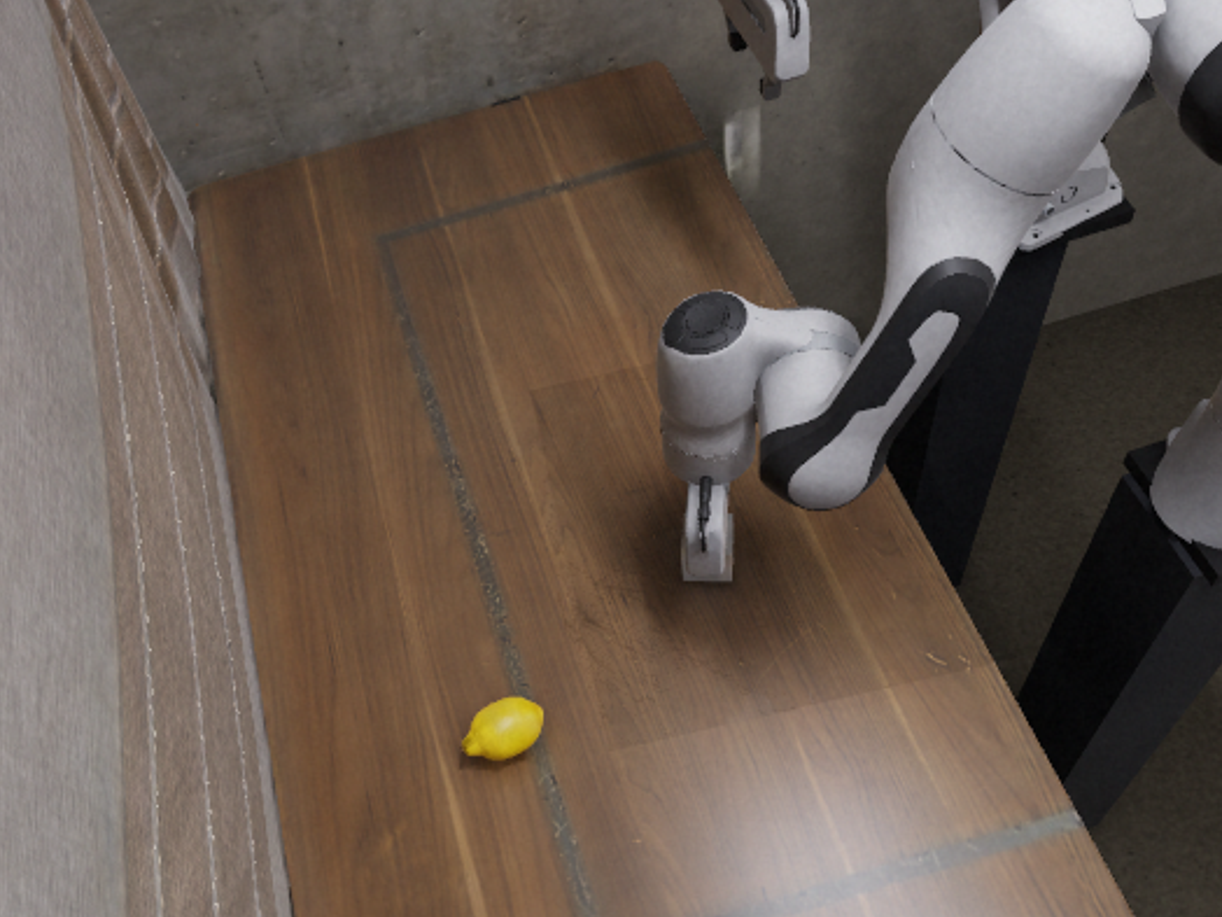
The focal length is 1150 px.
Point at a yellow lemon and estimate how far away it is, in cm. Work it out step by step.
Position in the image: (516, 715)
Endpoints: (471, 729), (541, 729)
Size in the image = 541 - 471 = 70 px
Real size ≈ 6.9 cm
Distance = focal length × real size / size in the image = 1150 × 6.9 / 70 = 113.4 cm
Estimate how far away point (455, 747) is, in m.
1.18
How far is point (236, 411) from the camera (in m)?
1.47
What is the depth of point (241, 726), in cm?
112.7
